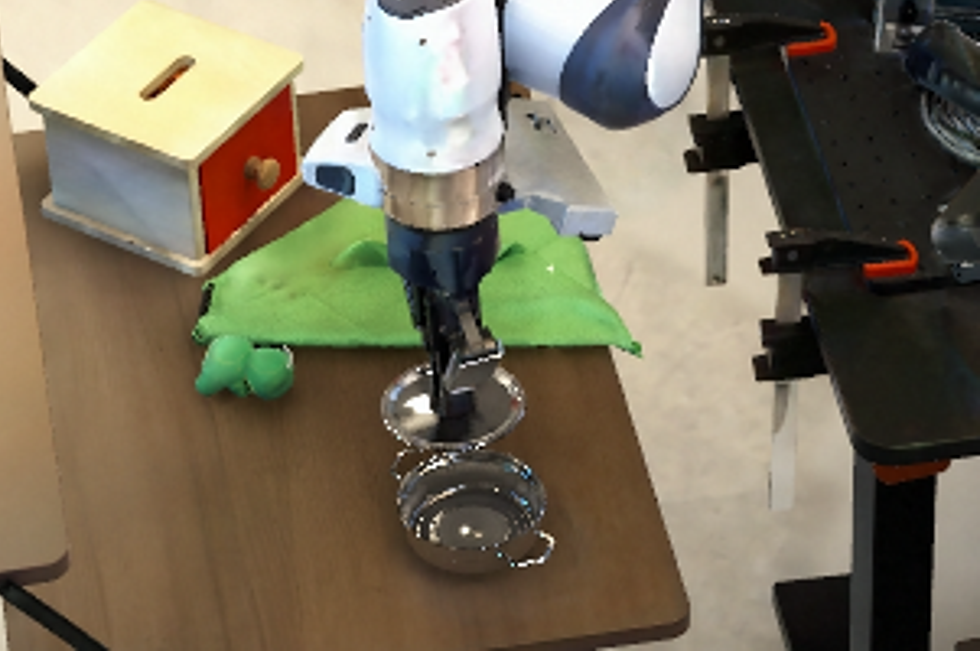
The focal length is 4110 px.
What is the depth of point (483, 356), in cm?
269.0
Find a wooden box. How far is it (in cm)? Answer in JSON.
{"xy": [210, 177], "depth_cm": 298.5}
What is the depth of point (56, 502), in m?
2.647
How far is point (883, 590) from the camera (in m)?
3.185
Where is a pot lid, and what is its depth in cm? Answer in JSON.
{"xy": [428, 424], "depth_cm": 278.1}
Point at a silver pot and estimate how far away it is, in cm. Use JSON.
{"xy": [503, 525], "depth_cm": 277.7}
